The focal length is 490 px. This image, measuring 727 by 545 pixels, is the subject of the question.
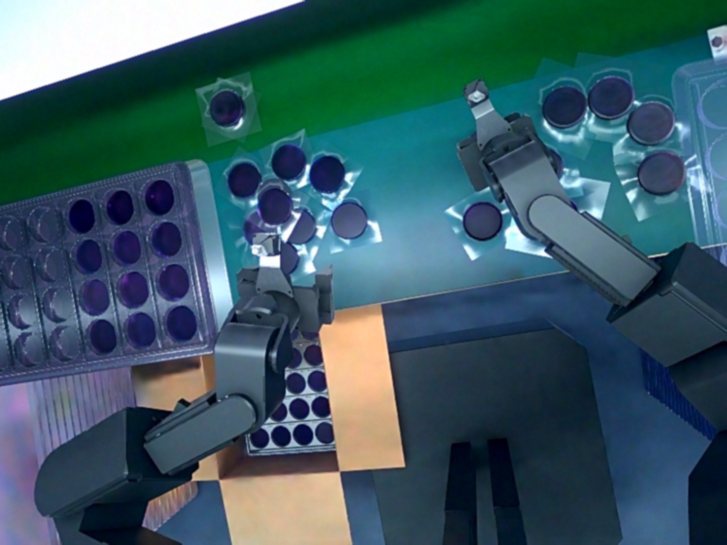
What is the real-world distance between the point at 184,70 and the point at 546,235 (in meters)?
0.70

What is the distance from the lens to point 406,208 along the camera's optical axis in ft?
2.62

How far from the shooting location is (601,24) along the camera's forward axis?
72.7 cm

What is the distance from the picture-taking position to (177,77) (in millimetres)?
880

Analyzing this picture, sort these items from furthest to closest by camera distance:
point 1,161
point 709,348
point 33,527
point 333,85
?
point 33,527 → point 1,161 → point 333,85 → point 709,348

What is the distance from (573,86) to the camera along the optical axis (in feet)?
2.39

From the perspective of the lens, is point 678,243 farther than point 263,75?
No

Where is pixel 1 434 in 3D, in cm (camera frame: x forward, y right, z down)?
(117.8, -87.5, 39.2)

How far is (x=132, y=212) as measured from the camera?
0.85 m

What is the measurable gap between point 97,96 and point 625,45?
2.977 feet

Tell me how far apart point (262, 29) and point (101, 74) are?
328 millimetres

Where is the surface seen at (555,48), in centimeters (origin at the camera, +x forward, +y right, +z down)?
(74.2, 29.1, -34.0)

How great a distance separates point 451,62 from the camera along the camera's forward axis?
776 millimetres

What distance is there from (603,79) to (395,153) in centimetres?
32.4

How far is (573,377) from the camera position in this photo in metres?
1.22

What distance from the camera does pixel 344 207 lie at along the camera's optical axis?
808 millimetres

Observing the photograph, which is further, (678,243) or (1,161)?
(1,161)
